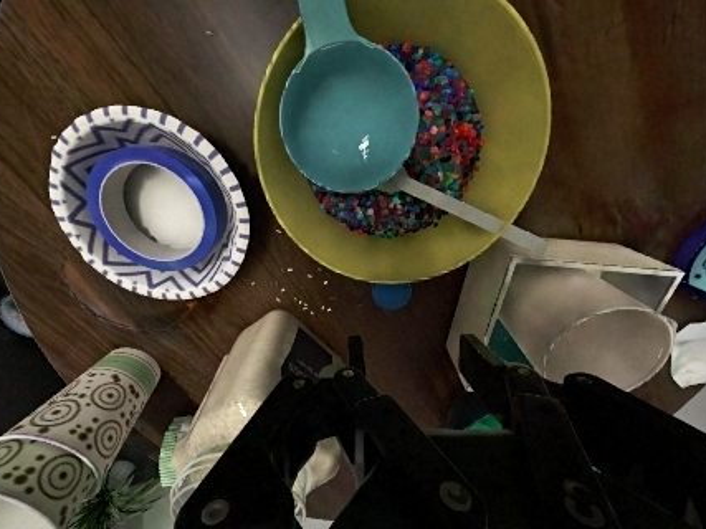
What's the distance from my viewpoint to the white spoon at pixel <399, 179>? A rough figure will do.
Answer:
21 cm
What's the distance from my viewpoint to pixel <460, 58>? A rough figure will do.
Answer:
19 cm
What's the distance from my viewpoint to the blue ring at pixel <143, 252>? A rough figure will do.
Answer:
24 cm
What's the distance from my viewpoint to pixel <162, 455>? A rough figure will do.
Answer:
35 cm
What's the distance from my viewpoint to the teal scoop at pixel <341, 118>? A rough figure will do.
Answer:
20 cm
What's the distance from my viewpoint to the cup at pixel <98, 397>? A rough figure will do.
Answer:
26 cm
